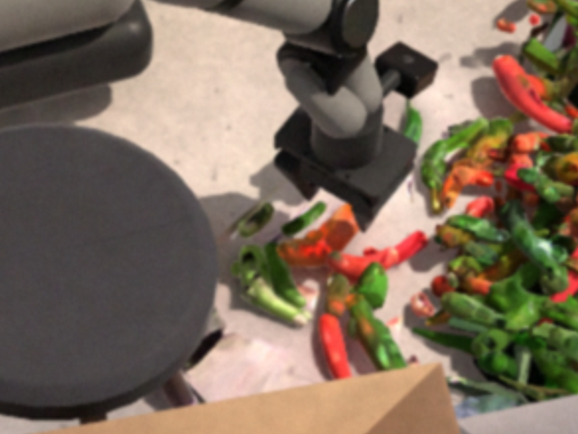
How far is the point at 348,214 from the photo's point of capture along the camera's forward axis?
12.643ft

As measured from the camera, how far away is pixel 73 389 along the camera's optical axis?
336.2 cm

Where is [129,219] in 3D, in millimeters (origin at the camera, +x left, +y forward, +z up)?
(119, 3444, -2)

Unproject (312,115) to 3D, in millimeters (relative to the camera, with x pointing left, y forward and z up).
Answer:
(-19, 3690, 81)

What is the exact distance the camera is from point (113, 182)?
3.463 meters

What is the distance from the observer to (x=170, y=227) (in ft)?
11.292

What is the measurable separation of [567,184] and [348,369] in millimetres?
249

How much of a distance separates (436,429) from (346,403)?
67 millimetres

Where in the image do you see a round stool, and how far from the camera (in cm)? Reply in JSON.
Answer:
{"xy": [24, 316], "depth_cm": 339.2}

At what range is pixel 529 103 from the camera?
12.844ft

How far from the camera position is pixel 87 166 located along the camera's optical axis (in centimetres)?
347.0

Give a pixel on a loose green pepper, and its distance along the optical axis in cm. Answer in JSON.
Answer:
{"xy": [261, 289], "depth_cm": 381.2}

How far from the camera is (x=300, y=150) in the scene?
375.5 centimetres

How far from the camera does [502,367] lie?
3.765 m
